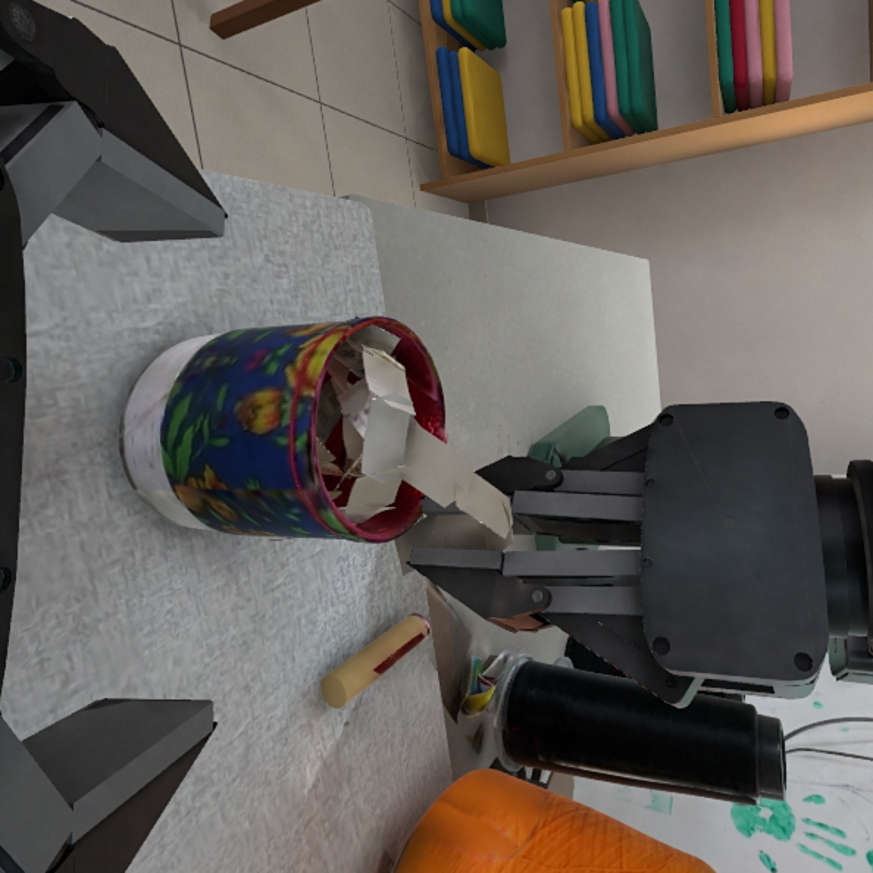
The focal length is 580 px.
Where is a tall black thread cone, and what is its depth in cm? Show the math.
Position in the image: (670, 742)
Edges: (502, 708), (786, 761)
Span in pixels = √((786 − 502)² + (761 − 708)²) = 289 px
Real span ≈ 18.7 cm
Depth = focal length × real span ÷ span in pixels = 580 × 18.7 ÷ 289 = 37.5 cm
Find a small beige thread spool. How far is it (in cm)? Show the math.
Position in the image: (393, 640)
Edges: (324, 699), (424, 618)
Span in pixels = √((424 − 324)² + (699 − 618)²) = 129 px
Real span ≈ 7.1 cm
Depth = focal length × real span ÷ span in pixels = 580 × 7.1 ÷ 129 = 31.9 cm
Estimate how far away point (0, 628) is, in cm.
6.6
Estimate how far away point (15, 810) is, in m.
0.08
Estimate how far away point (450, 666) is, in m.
0.43
